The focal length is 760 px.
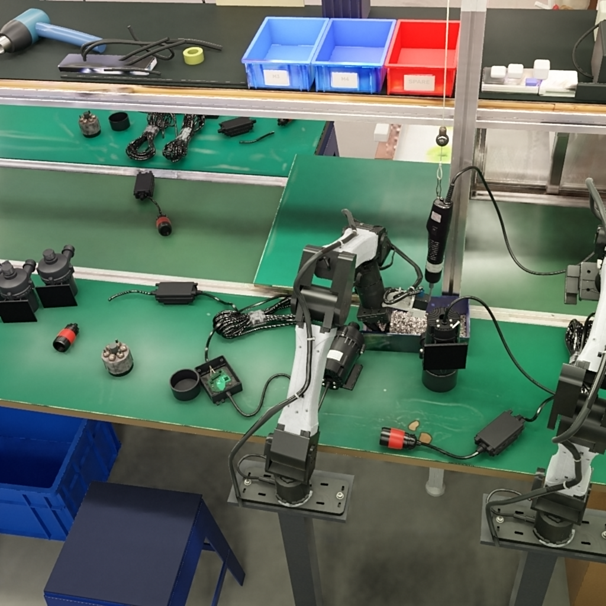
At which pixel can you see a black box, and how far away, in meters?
(176, 291), 1.796 meters

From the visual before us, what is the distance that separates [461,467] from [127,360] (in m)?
0.73

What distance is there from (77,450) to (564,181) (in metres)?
1.53

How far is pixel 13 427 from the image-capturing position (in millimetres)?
2465

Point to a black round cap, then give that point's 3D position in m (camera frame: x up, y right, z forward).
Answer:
[184, 380], at (-0.167, -0.253, 1.636)

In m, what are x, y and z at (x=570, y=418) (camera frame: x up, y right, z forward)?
(-0.155, 0.360, 1.025)

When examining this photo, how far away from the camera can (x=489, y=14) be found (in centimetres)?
163.7

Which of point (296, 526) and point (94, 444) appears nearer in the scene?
point (296, 526)

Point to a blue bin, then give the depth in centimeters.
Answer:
(358, 51), 155.6 centimeters

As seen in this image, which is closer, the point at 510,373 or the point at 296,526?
the point at 296,526

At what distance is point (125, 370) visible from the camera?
165.7 centimetres

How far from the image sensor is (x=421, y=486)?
89.03 inches

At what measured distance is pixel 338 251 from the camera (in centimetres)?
132.6

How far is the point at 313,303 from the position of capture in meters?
1.30

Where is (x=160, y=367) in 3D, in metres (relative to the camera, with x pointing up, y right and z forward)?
(-0.142, -0.314, 1.677)

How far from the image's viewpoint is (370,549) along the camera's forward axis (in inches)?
83.92

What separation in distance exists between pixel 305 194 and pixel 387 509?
93.7 cm

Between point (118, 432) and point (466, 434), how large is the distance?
4.502 ft

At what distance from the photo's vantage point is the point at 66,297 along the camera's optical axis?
181.9 cm

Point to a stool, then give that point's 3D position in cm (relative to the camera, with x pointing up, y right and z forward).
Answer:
[125,564], at (-56.8, -38.5, 166.0)

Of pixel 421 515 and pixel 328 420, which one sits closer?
pixel 328 420
